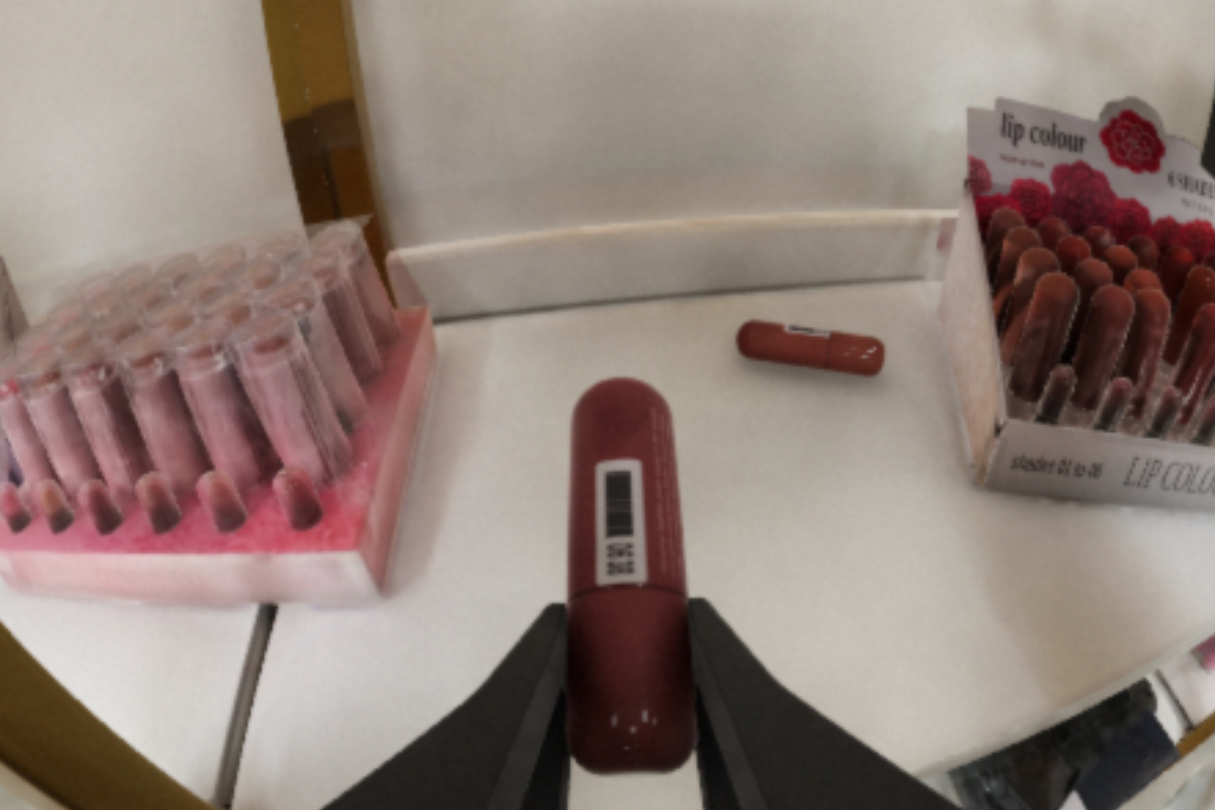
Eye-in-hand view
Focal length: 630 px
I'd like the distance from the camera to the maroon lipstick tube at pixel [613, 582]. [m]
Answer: 0.099
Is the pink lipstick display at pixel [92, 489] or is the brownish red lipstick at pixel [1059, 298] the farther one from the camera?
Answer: brownish red lipstick
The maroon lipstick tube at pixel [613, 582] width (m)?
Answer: 0.020
